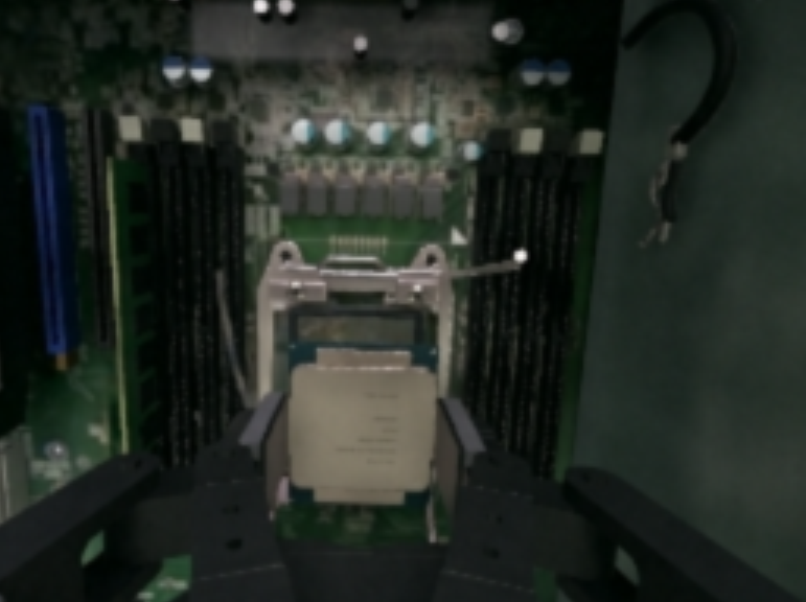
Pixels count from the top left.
How much more must the gripper move forward for its fingers to be level with the memory module? Answer in a sentence.
I'd say 28 mm.

The memory module sits on which side of the fingers, left or right? Tell me briefly.
The memory module? left.

up/down in my cam frame to face the memory module
Tell me briefly.
Direction: up.

